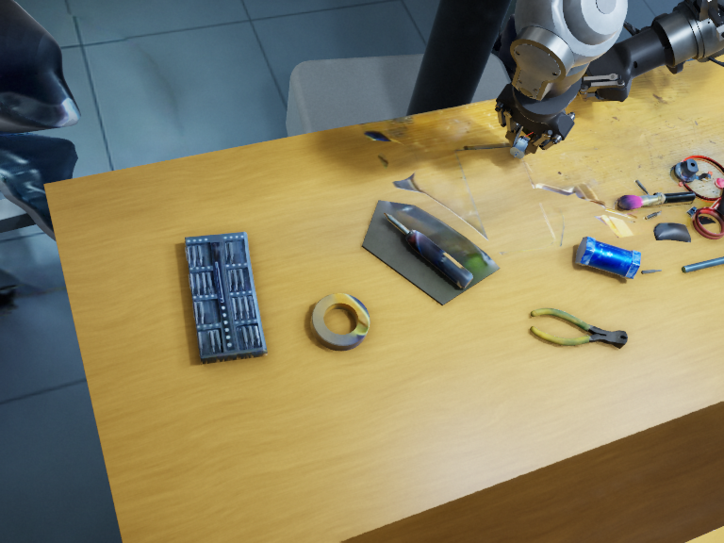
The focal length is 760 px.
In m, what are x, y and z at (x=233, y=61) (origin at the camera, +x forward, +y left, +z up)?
(2.186, 0.372, 0.606)

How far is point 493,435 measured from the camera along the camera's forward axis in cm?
80.0

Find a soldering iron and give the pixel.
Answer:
(440,262)

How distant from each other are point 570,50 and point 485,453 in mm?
407

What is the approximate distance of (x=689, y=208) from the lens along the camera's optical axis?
1000 millimetres

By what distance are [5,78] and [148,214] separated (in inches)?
27.02

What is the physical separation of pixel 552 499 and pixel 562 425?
0.082 metres

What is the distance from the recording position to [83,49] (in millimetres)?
2124

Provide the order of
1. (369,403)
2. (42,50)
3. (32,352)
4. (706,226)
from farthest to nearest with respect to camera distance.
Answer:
(32,352)
(42,50)
(706,226)
(369,403)

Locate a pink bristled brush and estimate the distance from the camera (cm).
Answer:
(671, 198), 98.8 cm

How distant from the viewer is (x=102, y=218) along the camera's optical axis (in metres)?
0.859

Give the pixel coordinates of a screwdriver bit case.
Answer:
(213, 306)

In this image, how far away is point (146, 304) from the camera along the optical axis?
0.814 m

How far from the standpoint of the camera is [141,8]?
2.238 m

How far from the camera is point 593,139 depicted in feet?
3.401

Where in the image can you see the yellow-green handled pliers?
(599, 335)

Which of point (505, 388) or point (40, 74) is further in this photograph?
point (40, 74)

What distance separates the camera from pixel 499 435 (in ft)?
2.626

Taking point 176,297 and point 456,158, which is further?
point 456,158

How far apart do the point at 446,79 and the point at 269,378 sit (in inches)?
37.12

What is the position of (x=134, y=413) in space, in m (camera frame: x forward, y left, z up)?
(0.754, 0.227, -0.141)

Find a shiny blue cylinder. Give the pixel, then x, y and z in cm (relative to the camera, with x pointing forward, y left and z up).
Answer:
[616, 262], at (90.2, -30.3, 1.1)
